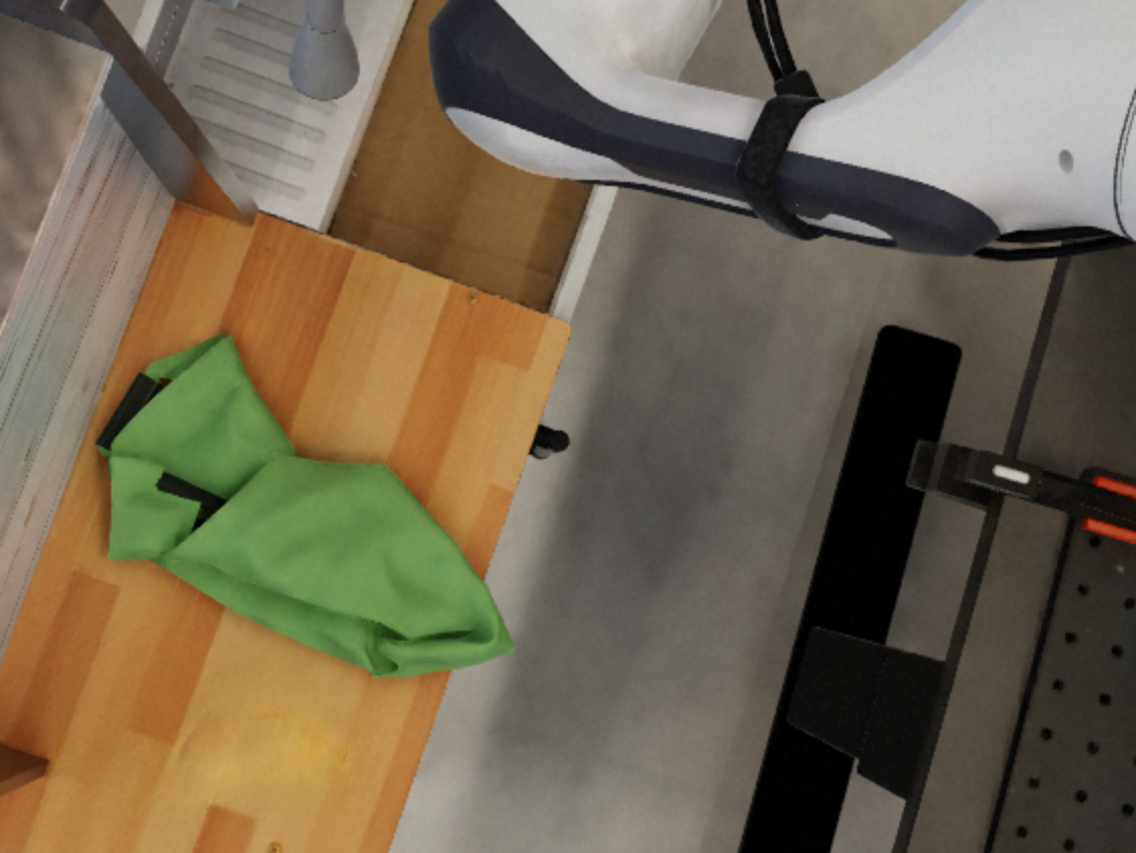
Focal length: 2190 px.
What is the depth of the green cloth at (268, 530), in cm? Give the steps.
Physical span ~ 23.8 cm
Edges: (119, 405), (434, 671)
Span in the image = sqrt((434 - 119)**2 + (671 - 405)**2) = 412 px
Depth = focal length * physical span / span in the image = 2190 * 23.8 / 412 = 126.5 cm
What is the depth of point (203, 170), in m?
1.101
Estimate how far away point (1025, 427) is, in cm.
115.2
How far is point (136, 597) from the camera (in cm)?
126.3
